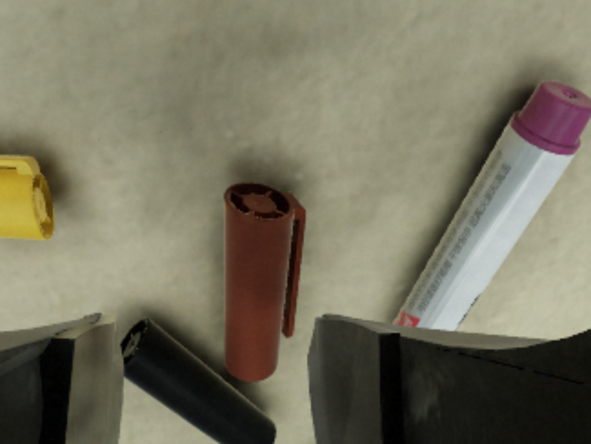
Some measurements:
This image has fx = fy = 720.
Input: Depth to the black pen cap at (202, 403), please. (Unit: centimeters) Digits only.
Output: 14.6
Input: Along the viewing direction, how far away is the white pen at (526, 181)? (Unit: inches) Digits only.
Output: 4.6
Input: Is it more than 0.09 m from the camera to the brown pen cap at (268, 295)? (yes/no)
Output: Yes.
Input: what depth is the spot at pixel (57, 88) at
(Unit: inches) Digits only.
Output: 4.5
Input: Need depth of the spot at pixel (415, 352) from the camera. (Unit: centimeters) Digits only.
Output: 6.9
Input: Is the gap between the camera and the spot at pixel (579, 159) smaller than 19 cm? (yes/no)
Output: Yes.
